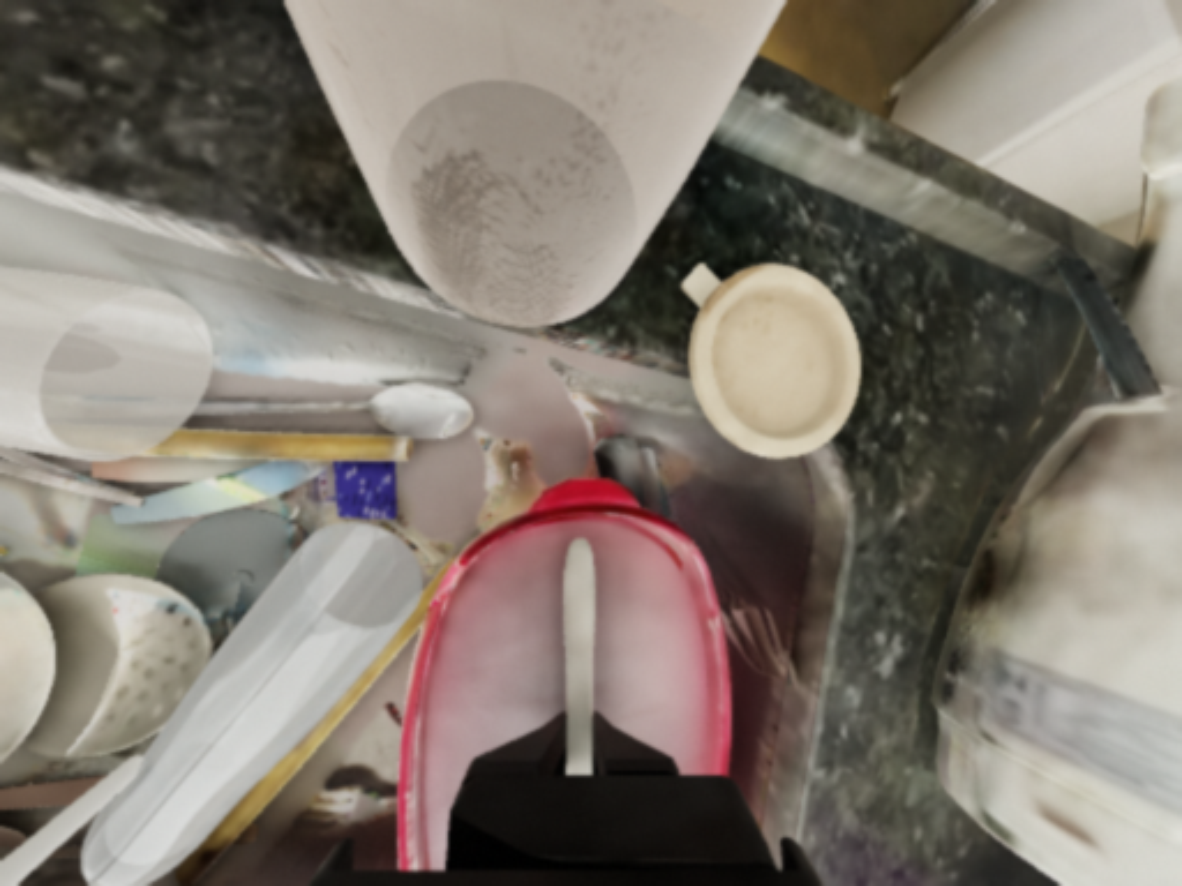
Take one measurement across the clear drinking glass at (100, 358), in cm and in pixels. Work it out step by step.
Physical size ≈ 7.9 cm
Edge pixels: (86, 458), (111, 281)
Size in the image = √((111 - 86)² + (458 - 281)²) = 179 px
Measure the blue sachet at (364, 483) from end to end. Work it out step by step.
Physical size ≈ 3.5 cm
Edge pixels: (364, 461), (364, 519)
Size in the image = 519 - 461 = 58 px
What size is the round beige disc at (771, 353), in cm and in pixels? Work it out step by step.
Physical size ≈ 7.7 cm
Edge pixels: (771, 263), (771, 456)
Size in the image = 456 - 263 = 193 px
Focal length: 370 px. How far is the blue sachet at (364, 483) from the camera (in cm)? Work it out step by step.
Distance = focal length × physical size / size in the image = 370 × 3.5 / 58 = 22.3 cm
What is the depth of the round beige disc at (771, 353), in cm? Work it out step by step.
Distance = focal length × physical size / size in the image = 370 × 7.7 / 193 = 14.8 cm
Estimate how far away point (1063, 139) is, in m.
1.09
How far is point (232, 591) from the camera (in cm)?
21.5
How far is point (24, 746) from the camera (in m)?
0.18
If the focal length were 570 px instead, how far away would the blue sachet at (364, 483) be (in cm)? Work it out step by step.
Distance = focal length × physical size / size in the image = 570 × 3.5 / 58 = 34.4 cm
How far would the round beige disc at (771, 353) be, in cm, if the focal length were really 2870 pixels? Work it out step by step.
Distance = focal length × physical size / size in the image = 2870 × 7.7 / 193 = 114.5 cm
